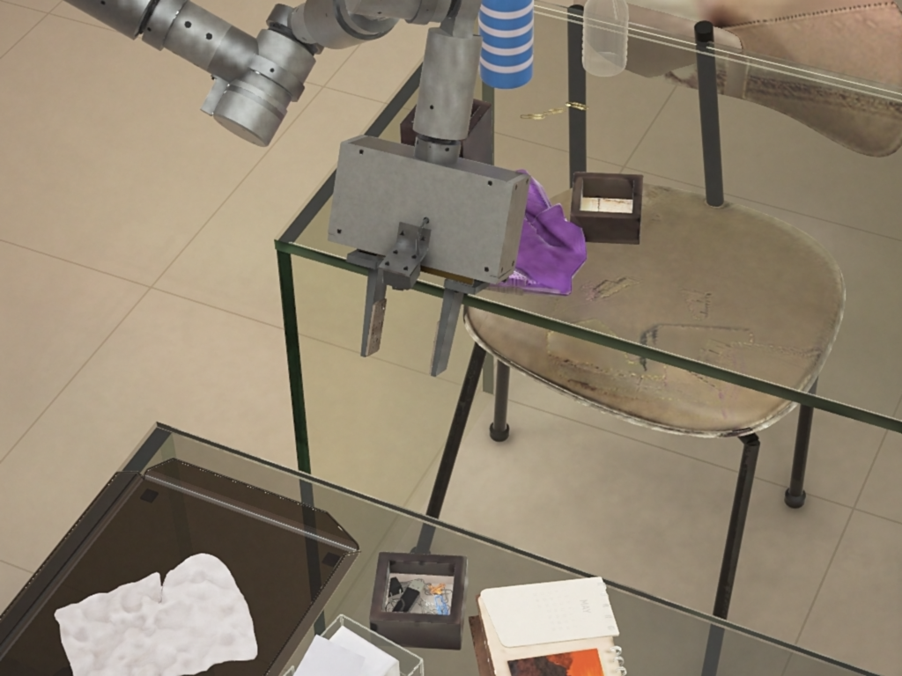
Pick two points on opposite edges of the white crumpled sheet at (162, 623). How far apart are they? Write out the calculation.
Actual size ≈ 16.5 cm
Edge pixels: (65, 649), (245, 601)
Size in the image = √((245 - 65)² + (649 - 601)²) = 186 px
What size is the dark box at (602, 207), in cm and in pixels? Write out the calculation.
Actual size ≈ 7.6 cm
Edge pixels: (570, 206), (641, 209)
Size in the image = √((641 - 570)² + (209 - 206)²) = 71 px
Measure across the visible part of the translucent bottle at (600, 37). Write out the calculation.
Actual size ≈ 5.4 cm
Edge pixels: (583, 37), (627, 38)
Size in the image = √((627 - 583)² + (38 - 37)²) = 44 px
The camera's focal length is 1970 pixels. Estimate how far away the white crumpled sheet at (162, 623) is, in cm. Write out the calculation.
Depth = focal length · actual size / size in the image = 1970 · 16.5 / 186 = 174.8 cm
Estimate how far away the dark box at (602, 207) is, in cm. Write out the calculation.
Depth = focal length · actual size / size in the image = 1970 · 7.6 / 71 = 210.9 cm
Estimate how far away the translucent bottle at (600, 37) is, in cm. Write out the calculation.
Depth = focal length · actual size / size in the image = 1970 · 5.4 / 44 = 241.8 cm
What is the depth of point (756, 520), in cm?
284.3
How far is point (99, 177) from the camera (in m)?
3.457
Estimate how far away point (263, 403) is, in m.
3.041
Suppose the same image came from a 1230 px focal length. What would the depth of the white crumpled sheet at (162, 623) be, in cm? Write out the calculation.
Depth = focal length · actual size / size in the image = 1230 · 16.5 / 186 = 109.1 cm
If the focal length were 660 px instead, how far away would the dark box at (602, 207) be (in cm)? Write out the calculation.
Depth = focal length · actual size / size in the image = 660 · 7.6 / 71 = 70.6 cm
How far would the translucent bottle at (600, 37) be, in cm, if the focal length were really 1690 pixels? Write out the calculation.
Depth = focal length · actual size / size in the image = 1690 · 5.4 / 44 = 207.4 cm
